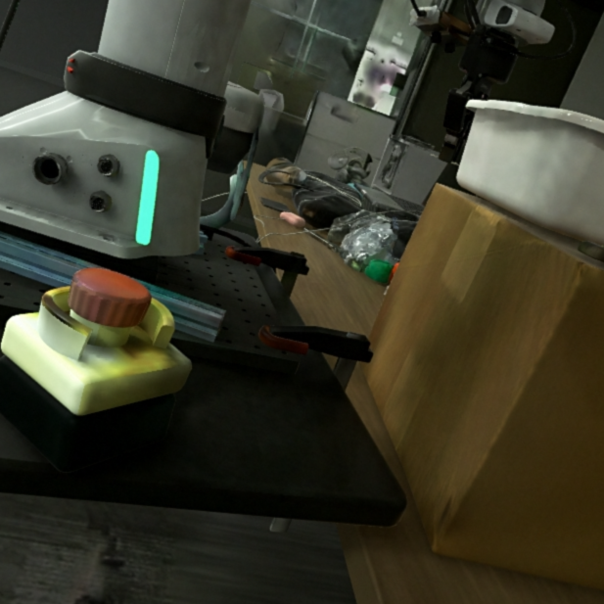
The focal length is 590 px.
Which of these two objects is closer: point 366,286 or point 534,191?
point 534,191

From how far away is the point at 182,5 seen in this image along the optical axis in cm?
44.7

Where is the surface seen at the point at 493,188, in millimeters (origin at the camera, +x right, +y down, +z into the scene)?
(195, -116, 601)

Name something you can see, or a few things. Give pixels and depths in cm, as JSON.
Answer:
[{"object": "stop button", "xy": [72, 362], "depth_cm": 29.4}, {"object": "green toy", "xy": [379, 267], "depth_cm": 123.2}, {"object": "clear plastic bag", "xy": [364, 243], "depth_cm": 130.7}]

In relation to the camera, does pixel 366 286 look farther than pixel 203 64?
Yes

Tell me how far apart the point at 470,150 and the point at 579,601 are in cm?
46.6

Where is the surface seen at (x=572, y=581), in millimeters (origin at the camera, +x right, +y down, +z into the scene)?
(232, 240, 506)

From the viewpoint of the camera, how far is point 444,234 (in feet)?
2.16

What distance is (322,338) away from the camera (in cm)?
52.6

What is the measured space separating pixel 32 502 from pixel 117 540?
0.21 m

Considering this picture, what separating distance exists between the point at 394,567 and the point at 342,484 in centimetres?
11.7

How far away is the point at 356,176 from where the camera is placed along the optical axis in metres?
2.39

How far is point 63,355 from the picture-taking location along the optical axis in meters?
0.30

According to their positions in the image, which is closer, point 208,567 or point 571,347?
point 571,347

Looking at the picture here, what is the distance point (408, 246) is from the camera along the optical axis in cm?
75.1

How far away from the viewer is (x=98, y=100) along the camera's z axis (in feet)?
1.52

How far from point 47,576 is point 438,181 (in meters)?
1.46

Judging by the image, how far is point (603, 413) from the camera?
1.451ft
